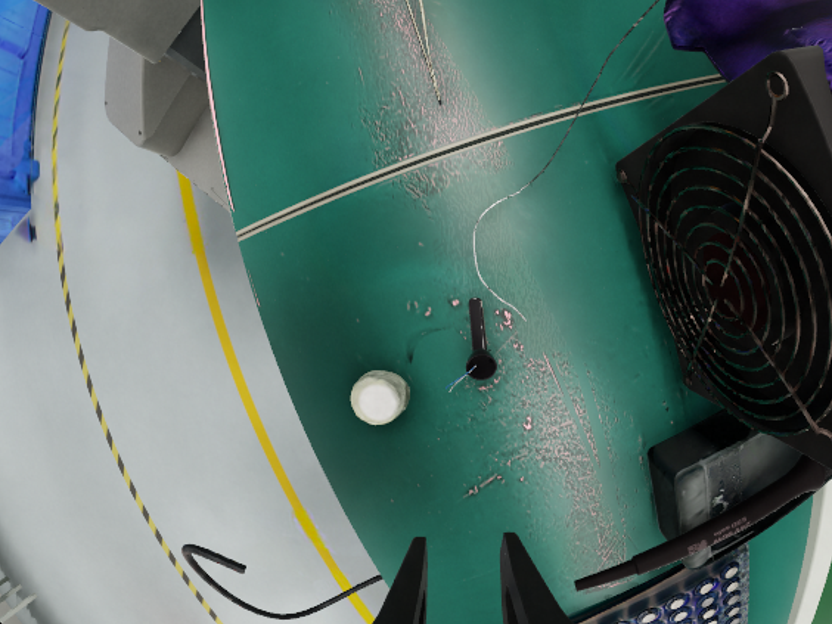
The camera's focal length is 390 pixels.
Operator: What is the vertical displacement of the clear plastic tray at (655, 592) from the gripper axis in the end effector's frame (centimeters)?
Robot: 15 cm down
Operator: What is the vertical displacement of the black cord from the gripper axis in the end effector's frame (centimeters)?
Robot: 10 cm down
Operator: What is the vertical displacement of the spot at pixel (444, 50) from the gripper axis in the end effector's frame (centimeters)?
Robot: 15 cm up
Operator: What is the vertical displacement of the black fume fan at (773, 139) from the gripper axis in the end effector's frame (centimeters)?
Robot: 11 cm up
Operator: Sideways, where's the black cord compared to the fingertips (centimeters)?
Robot: 14 cm to the left
Operator: Is the robot's tool lined up with the white short cylinder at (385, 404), allowing 1.5 cm of error? (Y/N)
Robot: N
